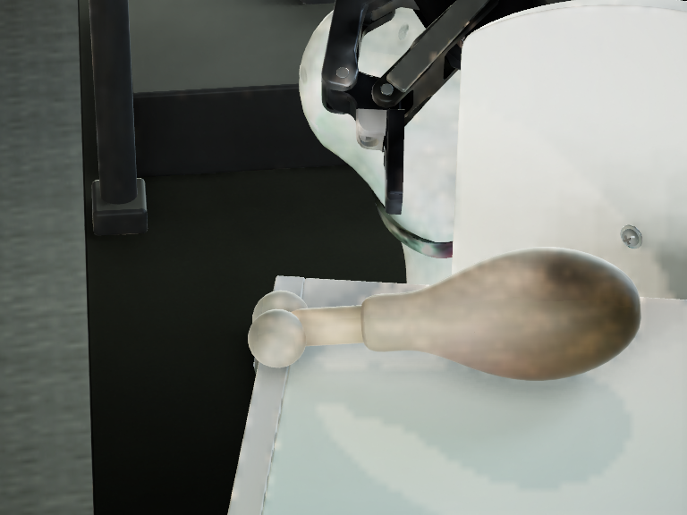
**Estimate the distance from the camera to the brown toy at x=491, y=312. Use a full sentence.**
From the lens, the brown toy at x=491, y=312 is about 24 in away.

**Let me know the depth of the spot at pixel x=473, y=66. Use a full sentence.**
The spot at pixel x=473, y=66 is at a depth of 31 in.

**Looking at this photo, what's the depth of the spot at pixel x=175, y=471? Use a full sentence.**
The camera sees the spot at pixel x=175, y=471 at a depth of 65 in.

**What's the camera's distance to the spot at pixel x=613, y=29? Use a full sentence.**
The spot at pixel x=613, y=29 lies at roughly 29 in from the camera.

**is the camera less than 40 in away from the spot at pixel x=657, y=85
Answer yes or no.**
yes

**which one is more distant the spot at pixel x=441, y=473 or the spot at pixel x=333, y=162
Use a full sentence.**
Between the spot at pixel x=441, y=473 and the spot at pixel x=333, y=162, the greater distance from the camera belongs to the spot at pixel x=333, y=162.

